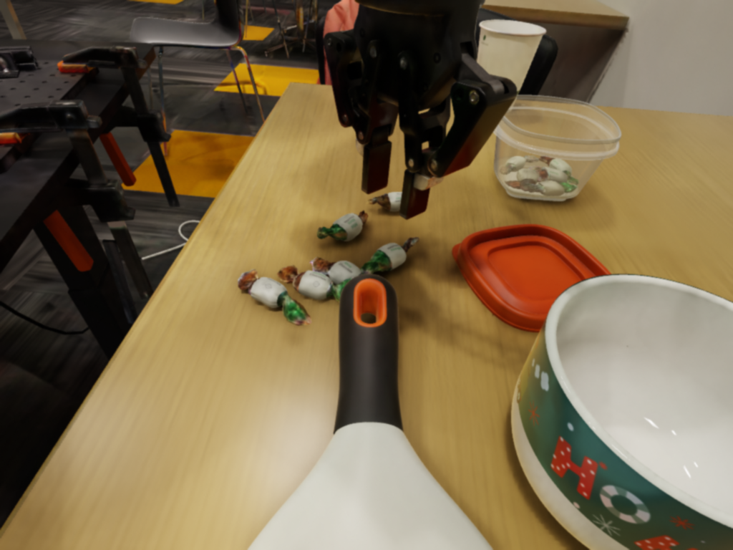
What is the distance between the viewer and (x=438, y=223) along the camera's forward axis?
1.293 ft

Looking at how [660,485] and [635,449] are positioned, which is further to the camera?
[635,449]

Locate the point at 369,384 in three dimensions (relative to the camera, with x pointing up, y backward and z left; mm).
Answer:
(-59, -224, -2)

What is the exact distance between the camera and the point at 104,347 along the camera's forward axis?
74.7 centimetres

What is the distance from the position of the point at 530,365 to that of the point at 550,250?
0.199 metres

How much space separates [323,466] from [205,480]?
0.214ft

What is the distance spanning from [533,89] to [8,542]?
93.0 cm

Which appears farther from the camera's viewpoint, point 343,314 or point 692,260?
point 692,260

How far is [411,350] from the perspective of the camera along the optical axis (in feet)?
0.916

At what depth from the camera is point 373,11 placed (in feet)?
0.774

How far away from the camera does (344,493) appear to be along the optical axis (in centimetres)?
18.2

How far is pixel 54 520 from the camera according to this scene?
0.636ft

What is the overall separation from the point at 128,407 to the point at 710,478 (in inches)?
12.37

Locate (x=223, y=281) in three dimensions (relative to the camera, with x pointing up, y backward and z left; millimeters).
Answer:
(-5, -319, 110)

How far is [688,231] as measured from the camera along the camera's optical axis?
40.5cm

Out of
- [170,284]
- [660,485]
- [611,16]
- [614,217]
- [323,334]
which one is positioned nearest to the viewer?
[660,485]

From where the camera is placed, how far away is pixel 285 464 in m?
0.219
